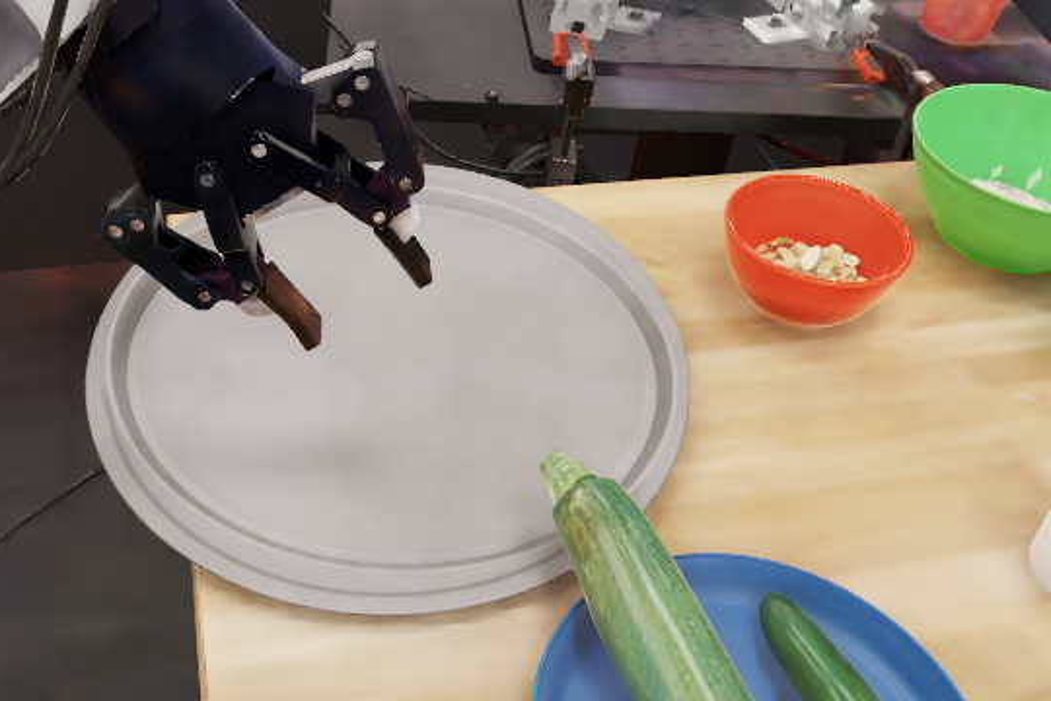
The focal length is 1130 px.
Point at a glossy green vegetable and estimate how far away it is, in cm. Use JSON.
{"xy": [783, 629], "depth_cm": 48.9}
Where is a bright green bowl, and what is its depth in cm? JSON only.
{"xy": [942, 137], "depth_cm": 77.8}
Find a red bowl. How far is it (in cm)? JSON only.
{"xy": [853, 213], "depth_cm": 70.0}
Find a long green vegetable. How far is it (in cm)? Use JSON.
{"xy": [619, 534], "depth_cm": 47.6}
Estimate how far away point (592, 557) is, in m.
0.477
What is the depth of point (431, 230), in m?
0.728
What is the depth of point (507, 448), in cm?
59.0
